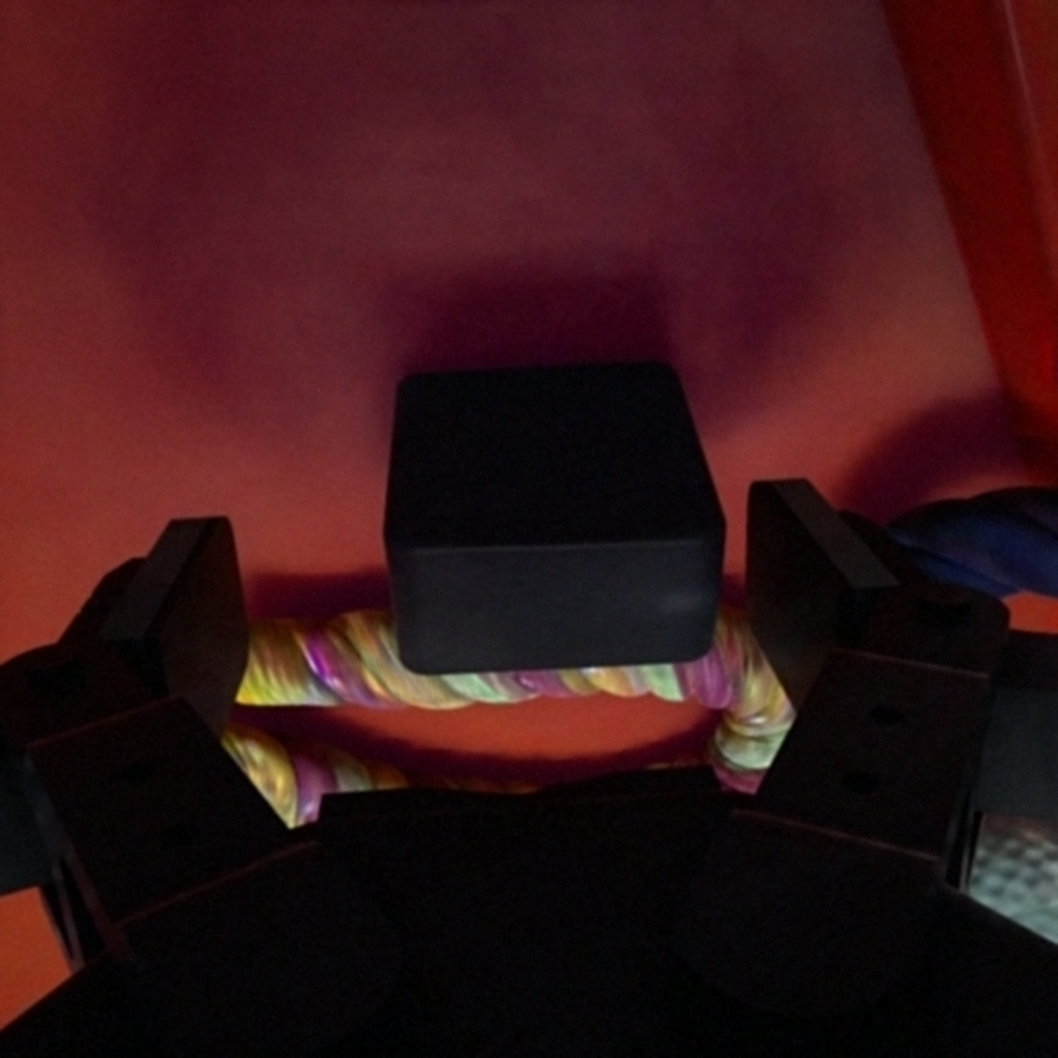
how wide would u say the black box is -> 0.042 meters.
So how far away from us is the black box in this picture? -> 0.138 meters.
